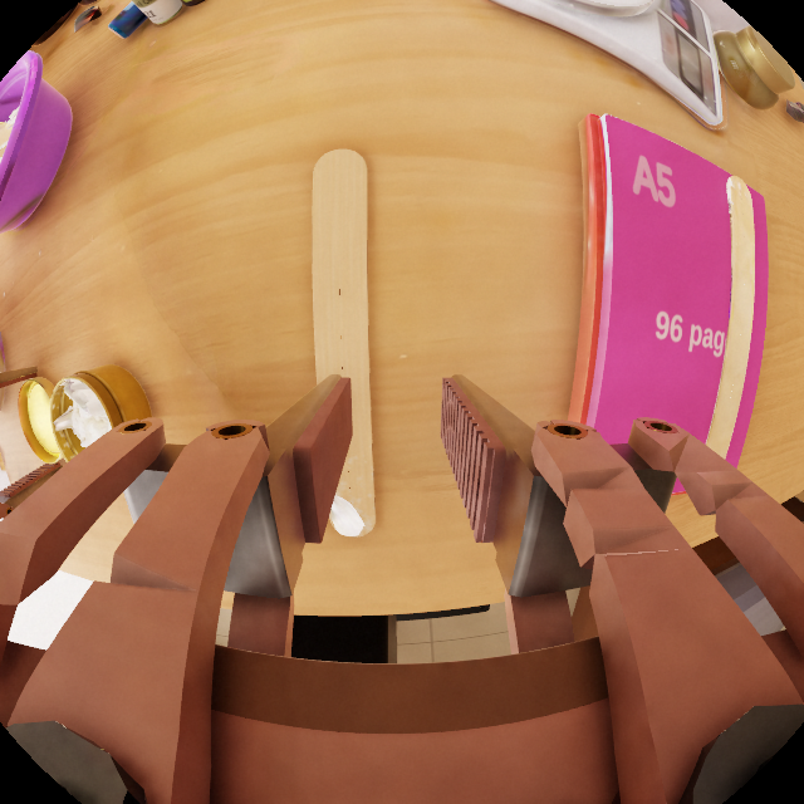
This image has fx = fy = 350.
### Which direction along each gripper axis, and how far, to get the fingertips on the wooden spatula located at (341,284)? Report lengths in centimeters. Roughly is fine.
left by 2, up by 4 and forward by 6

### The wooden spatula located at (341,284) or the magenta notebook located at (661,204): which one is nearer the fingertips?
wooden spatula

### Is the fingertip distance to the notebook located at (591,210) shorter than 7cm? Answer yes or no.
no

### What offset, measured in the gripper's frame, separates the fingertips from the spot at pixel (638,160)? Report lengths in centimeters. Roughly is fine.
right by 12, up by 12 and forward by 4

